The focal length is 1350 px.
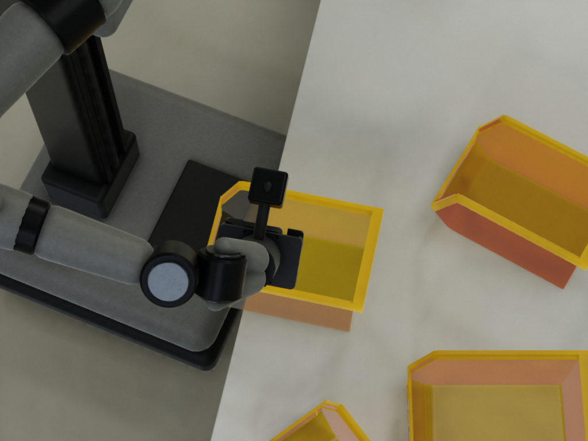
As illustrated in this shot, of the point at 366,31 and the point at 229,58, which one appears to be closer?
the point at 366,31

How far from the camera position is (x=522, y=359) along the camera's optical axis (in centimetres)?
174.9

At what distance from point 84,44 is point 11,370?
820 mm

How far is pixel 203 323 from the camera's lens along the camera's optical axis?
2.496 m

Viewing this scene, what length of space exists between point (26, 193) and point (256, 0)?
62.79 inches

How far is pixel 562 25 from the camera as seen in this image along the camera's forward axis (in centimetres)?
209.1

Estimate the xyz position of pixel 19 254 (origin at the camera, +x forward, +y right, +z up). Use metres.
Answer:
(2.549, -0.518, -0.063)

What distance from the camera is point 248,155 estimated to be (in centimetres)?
263.0

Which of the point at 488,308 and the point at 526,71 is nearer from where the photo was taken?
the point at 488,308

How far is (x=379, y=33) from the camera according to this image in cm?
208.6

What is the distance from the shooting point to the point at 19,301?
8.922ft

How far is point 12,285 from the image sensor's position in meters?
2.624

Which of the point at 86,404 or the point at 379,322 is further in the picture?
the point at 86,404

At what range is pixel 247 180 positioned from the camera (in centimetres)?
260.9

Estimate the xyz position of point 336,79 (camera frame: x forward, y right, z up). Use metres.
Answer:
(2.053, 0.064, 0.214)

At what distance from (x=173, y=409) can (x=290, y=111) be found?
2.275 ft

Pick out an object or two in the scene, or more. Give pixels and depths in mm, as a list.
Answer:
- yellow-orange bin (508, 189): 1978 mm

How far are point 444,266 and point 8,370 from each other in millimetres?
1091
